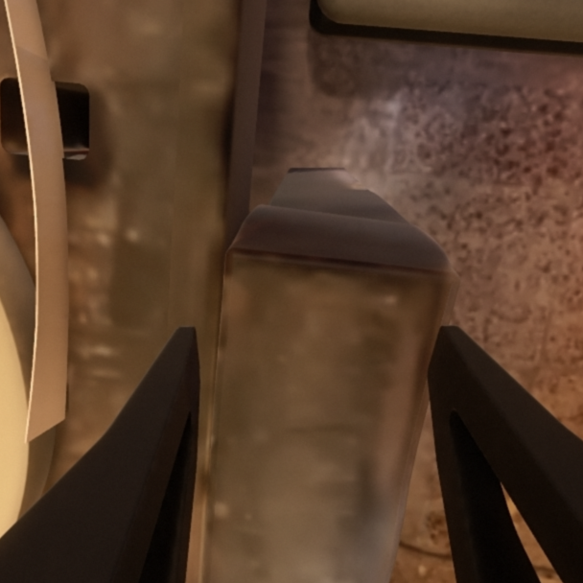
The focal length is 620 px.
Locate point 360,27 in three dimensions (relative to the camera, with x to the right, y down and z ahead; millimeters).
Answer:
(93, -358, 865)

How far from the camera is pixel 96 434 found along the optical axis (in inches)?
7.77

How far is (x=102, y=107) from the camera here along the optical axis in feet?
0.568

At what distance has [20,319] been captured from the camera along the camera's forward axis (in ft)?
0.566

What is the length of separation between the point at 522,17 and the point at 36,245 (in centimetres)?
77.9

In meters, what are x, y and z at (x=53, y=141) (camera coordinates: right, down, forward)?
(-0.066, -0.041, 0.171)

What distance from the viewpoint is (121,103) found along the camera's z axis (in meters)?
0.173

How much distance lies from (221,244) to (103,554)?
135 millimetres

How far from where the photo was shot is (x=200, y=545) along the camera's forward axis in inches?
8.39

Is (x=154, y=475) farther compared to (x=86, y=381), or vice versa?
(x=86, y=381)

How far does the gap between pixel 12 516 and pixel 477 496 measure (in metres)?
0.141

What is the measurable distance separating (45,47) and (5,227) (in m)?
0.052

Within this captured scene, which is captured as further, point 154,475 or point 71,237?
point 71,237

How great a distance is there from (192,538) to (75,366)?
2.82 inches

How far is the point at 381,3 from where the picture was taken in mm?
780

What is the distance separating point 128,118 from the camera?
0.569 ft

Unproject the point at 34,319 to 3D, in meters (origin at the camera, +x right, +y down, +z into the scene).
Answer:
(-0.076, 0.008, 0.180)

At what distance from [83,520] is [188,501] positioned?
1.60 inches

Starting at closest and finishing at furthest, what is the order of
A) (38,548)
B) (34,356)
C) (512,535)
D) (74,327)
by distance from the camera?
(38,548), (512,535), (34,356), (74,327)

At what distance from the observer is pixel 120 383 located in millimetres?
193

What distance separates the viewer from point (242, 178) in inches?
8.75

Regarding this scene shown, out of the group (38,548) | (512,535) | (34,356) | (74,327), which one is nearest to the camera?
(38,548)

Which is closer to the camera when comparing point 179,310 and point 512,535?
point 512,535
